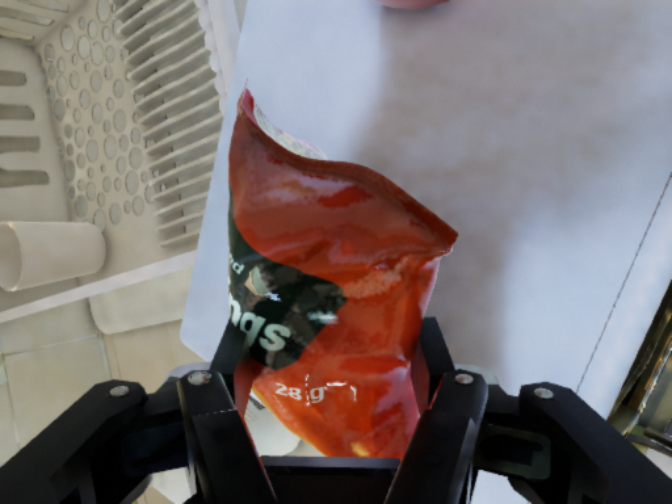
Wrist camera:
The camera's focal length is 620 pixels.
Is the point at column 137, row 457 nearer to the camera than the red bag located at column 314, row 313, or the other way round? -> point at column 137, row 457
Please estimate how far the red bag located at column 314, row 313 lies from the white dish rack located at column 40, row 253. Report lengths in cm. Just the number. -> 53.1
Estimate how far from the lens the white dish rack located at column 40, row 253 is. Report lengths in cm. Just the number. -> 61.7
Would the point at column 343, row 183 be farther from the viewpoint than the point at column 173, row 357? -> No.
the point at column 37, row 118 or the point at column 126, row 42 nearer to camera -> point at column 126, row 42
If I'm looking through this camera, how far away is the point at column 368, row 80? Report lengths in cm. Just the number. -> 25.6
